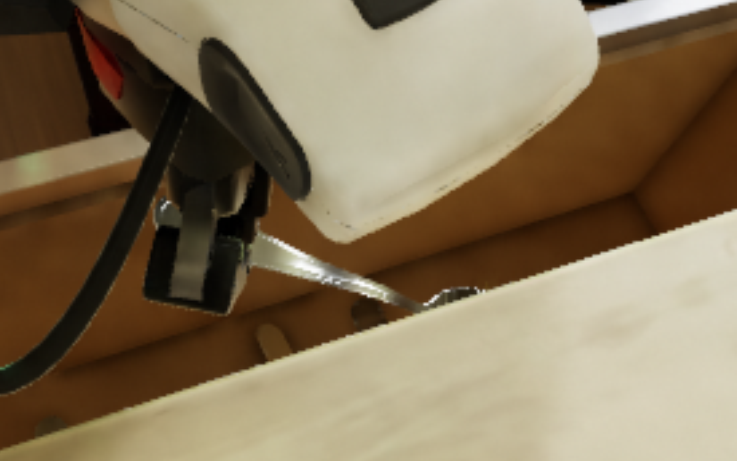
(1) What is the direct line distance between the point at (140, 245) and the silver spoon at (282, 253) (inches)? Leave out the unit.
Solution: 3.6
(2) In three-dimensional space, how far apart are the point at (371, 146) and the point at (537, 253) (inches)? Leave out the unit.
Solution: 18.5
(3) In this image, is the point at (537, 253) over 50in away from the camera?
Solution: No
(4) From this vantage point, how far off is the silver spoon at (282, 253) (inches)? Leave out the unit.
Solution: 14.3
